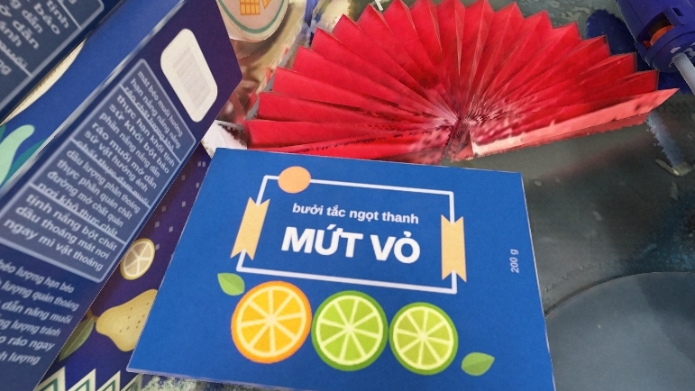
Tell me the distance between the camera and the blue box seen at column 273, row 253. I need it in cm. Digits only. 12.6
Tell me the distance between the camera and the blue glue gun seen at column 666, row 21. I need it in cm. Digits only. 24.2
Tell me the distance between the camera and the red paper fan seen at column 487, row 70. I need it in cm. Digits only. 22.9
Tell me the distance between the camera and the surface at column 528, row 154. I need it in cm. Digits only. 21.0
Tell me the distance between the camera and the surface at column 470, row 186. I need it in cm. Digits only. 13.9
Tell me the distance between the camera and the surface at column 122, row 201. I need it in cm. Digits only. 10.9
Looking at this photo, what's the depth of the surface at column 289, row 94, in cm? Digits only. 23.2
